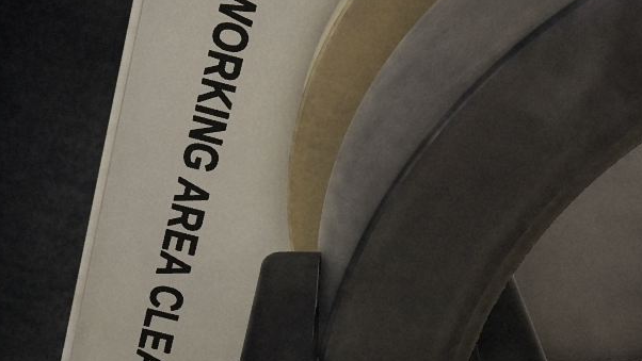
the spot at pixel (87, 349) distance from lens - 21 cm.
point-to-point distance the spot at pixel (227, 360)–the spot at pixel (599, 98) - 13 cm.
Distance (the spot at pixel (272, 269), the spot at pixel (223, 246)) - 9 cm.
depth of the spot at pixel (227, 360) - 21 cm.
the spot at pixel (160, 196) depth beyond the spot at pixel (599, 98) - 11 cm.
sensor-to-spot at pixel (223, 246) distance - 20 cm.
